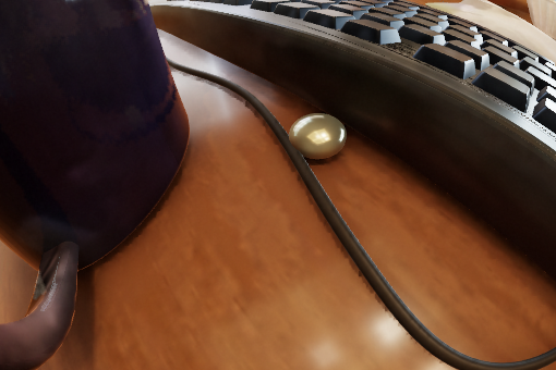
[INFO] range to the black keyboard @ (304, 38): 7.6 centimeters.
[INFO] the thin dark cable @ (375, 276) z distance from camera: 5.4 centimeters.
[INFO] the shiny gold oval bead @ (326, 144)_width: 1.6 centimeters.
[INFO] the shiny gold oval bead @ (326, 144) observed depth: 7.4 centimeters.
